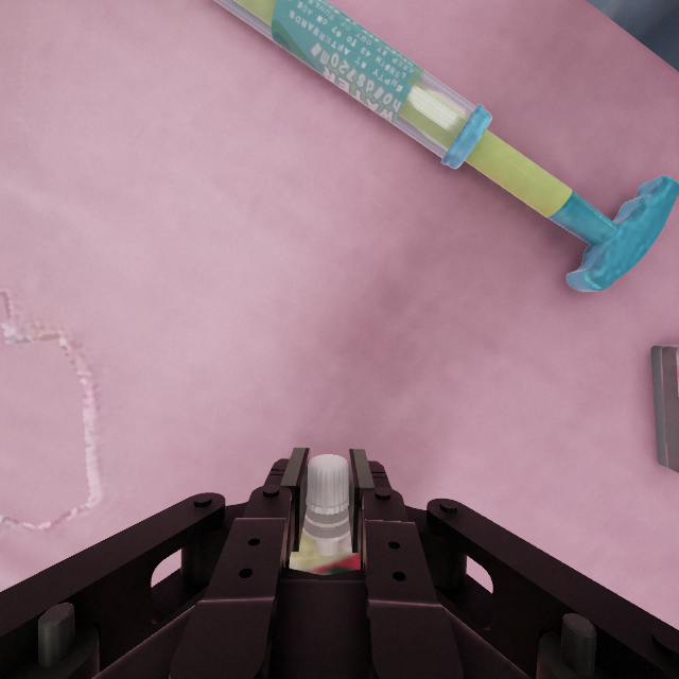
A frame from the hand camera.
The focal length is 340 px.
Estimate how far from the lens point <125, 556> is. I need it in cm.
Depth: 7.5 centimeters.
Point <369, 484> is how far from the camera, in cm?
11.4 centimeters, roughly.
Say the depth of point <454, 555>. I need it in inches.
The depth is 3.7 inches.
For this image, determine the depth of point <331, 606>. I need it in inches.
2.5 inches from the camera.
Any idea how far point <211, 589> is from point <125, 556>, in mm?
I get 28 millimeters.
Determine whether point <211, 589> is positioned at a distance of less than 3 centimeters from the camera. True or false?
false
